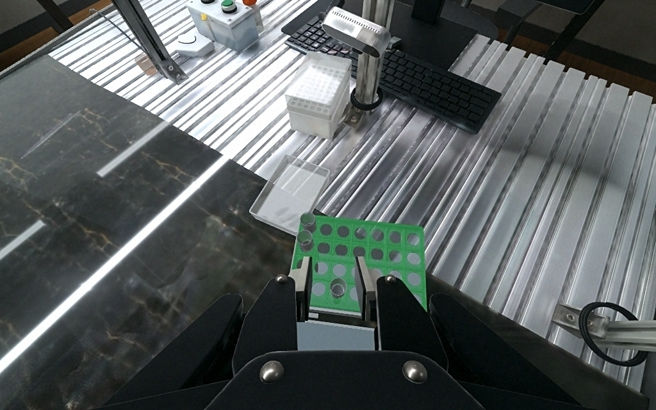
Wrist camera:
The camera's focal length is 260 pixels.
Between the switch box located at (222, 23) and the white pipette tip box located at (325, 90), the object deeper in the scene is the switch box.
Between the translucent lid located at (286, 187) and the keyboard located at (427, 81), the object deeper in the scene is the keyboard.
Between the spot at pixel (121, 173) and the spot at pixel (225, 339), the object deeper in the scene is the spot at pixel (121, 173).
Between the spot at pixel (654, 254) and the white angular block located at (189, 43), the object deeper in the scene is the white angular block located at (189, 43).
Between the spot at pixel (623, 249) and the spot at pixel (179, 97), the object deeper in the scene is the spot at pixel (179, 97).
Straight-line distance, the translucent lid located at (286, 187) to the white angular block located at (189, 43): 0.43 m.
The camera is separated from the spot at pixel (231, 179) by 0.44 m.
